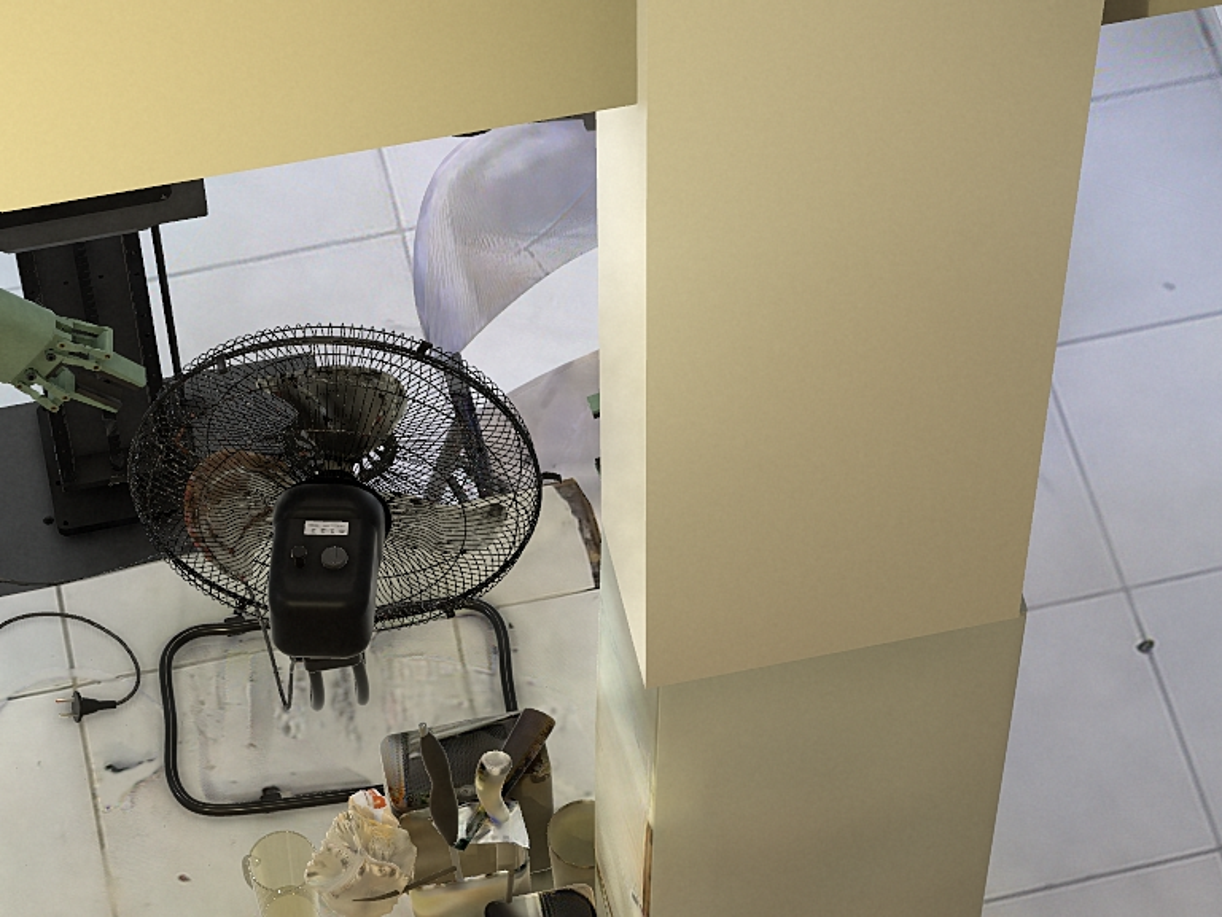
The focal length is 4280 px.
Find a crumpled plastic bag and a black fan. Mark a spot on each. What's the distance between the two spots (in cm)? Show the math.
Crumpled plastic bag: pixel (355, 858), depth: about 411.0 cm
Black fan: pixel (314, 615), depth: about 413.6 cm
Offset across the image: about 23.7 cm
Depth offset = 413.6 - 411.0 = 2.6 cm
Total distance = sqrt(offset across the image^2 + depth offset^2) = sqrt(23.7^2 + 2.6^2) = 23.8 cm
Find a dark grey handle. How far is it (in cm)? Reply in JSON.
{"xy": [430, 745], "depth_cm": 407.1}
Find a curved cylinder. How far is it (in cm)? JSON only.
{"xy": [487, 772], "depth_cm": 411.7}
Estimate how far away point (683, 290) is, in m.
3.158
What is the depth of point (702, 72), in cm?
295.2
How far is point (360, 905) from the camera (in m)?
4.110
